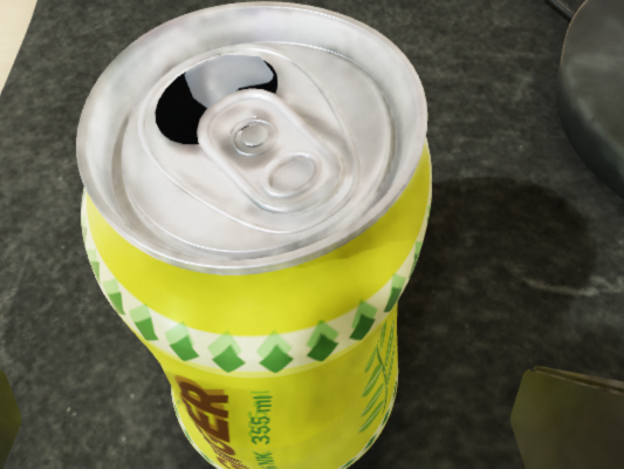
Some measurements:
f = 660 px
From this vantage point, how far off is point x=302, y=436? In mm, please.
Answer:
Depth: 122 mm.
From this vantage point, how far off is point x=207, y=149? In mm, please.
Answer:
Depth: 102 mm.
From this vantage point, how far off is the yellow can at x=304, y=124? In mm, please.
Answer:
Depth: 103 mm.
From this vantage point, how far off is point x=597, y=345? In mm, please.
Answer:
Depth: 208 mm.
